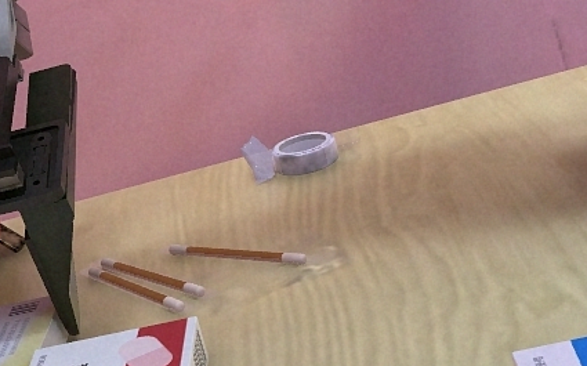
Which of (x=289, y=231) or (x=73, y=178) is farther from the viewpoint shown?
(x=289, y=231)

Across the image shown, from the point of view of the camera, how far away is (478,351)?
0.47 m

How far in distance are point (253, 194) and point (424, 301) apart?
0.19m

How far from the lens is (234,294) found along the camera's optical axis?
568mm

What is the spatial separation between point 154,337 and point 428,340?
0.11 metres

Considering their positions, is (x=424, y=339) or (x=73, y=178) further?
(x=73, y=178)

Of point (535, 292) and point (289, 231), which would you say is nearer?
point (535, 292)

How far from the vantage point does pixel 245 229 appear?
0.64 m

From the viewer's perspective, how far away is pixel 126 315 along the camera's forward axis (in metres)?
0.57

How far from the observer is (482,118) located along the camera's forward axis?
71.3 cm

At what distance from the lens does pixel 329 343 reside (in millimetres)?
504

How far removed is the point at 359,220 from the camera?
616 millimetres

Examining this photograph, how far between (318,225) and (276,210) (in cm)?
3.9

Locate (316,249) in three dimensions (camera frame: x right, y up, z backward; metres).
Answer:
(0.011, -0.032, -0.594)

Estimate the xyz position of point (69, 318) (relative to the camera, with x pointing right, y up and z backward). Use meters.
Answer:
(-0.100, -0.060, -0.550)

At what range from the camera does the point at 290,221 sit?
63.5 cm

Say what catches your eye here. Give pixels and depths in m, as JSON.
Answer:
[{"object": "small tape roll", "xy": [303, 147], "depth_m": 0.713}, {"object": "cotton swab", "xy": [299, 261], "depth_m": 0.578}]

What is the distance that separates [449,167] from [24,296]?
0.750 feet
